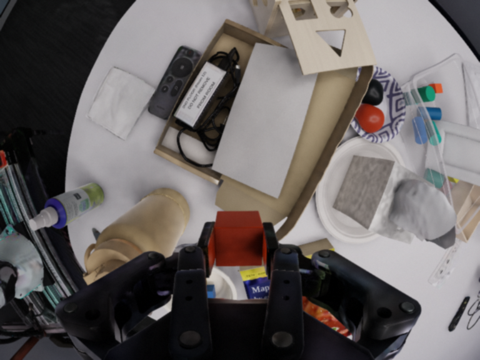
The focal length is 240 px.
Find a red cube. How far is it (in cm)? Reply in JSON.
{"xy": [231, 233], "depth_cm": 14.1}
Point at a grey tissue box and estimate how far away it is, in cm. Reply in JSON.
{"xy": [385, 177], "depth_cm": 31.4}
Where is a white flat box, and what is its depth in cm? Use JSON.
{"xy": [272, 137], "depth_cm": 35.2}
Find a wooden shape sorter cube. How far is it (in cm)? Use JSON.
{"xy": [311, 49], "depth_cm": 27.2}
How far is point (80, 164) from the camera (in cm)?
41.2
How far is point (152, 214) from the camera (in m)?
0.292
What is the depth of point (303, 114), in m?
0.336
